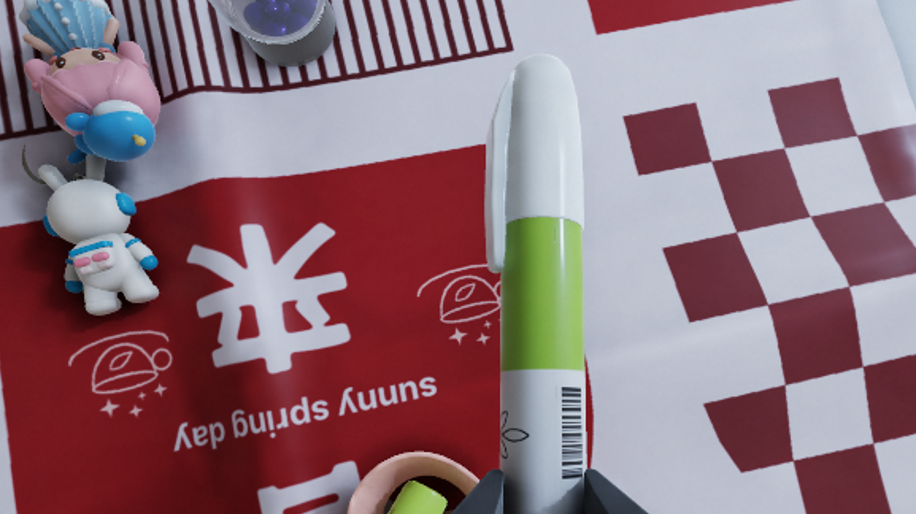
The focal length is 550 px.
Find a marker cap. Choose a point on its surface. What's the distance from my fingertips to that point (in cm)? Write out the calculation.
Where the fingertips would meet: pixel (542, 494), depth ~ 12.0 cm
Marker cap: pixel (534, 154), depth ~ 11.8 cm
Forward = object depth - fingertip depth = 11.8 - 12.0 = -0.2 cm
Right of the fingertips ~ -0.2 cm
Down from the fingertips ~ -7.3 cm
Total distance = sqrt(forward**2 + right**2 + down**2) = sqrt((-0.2)**2 + (-0.2)**2 + (-7.3)**2) = 7.3 cm
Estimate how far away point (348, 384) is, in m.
0.206
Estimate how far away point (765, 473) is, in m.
0.210
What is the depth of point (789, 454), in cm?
21.1
